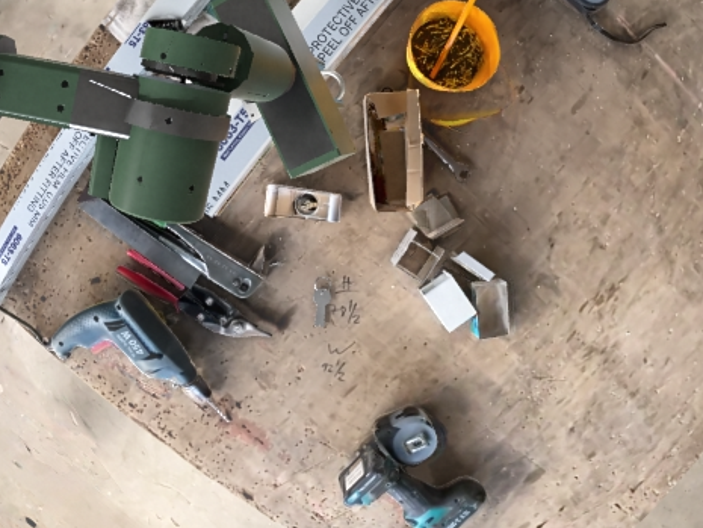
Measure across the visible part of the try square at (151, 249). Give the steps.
Real span ≈ 20.4 cm
Endpoints: (81, 191), (193, 283)
Span in the image = sqrt((193 - 81)^2 + (283 - 191)^2) = 145 px
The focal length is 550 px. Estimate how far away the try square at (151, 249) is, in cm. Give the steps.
Distance from the camera = focal length * real span / span in the image = 550 * 20.4 / 145 = 77.4 cm
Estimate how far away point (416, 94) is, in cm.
60.8
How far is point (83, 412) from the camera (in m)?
1.71
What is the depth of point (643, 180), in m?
0.70
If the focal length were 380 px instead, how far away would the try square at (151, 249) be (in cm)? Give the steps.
Distance from the camera = focal length * real span / span in the image = 380 * 20.4 / 145 = 53.5 cm
